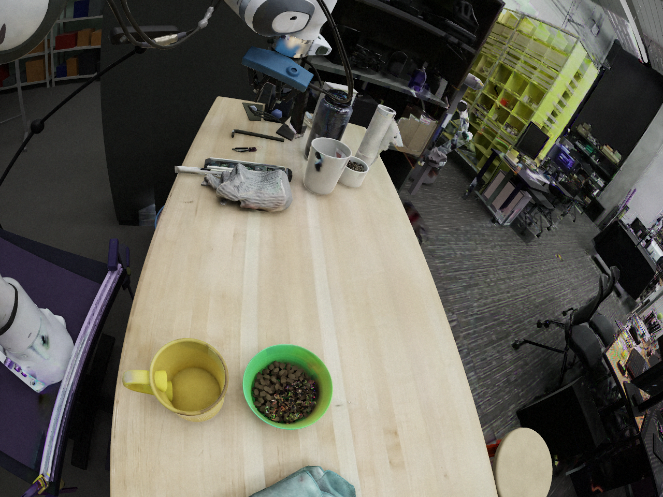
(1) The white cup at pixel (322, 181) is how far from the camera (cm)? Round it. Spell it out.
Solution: sixty-eight centimetres
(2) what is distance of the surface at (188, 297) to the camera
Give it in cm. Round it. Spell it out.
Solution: forty-three centimetres
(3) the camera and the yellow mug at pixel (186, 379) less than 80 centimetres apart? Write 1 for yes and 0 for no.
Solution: 1
